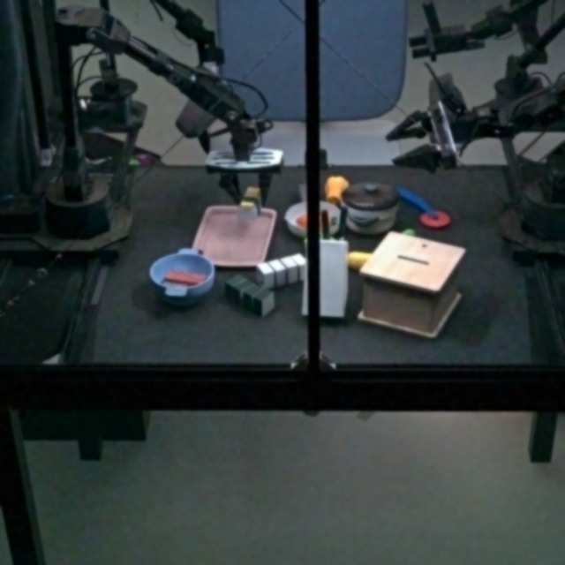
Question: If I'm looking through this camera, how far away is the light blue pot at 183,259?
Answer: approx. 228 cm

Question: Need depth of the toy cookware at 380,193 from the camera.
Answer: approx. 241 cm

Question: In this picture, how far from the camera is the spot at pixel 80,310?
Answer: approx. 219 cm

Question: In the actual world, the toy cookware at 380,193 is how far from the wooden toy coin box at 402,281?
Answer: approx. 37 cm

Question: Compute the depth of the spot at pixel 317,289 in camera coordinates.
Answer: approx. 194 cm

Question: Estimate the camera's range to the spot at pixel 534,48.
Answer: approx. 271 cm

